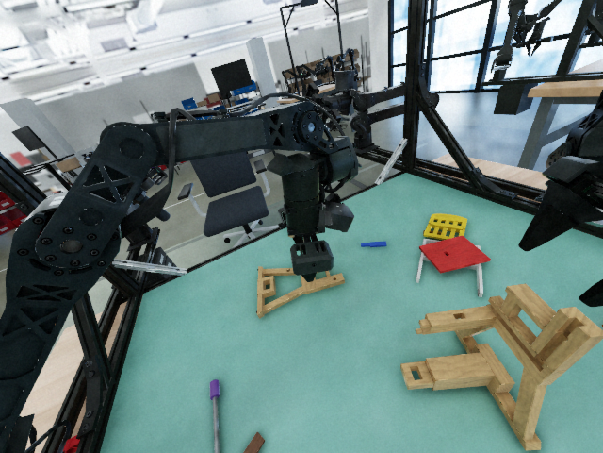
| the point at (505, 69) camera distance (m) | 1.260 |
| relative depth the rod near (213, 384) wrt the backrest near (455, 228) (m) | -0.134 |
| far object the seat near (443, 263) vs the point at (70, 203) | seat near (443, 263) |
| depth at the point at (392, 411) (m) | 0.264 |
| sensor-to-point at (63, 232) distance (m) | 0.154 |
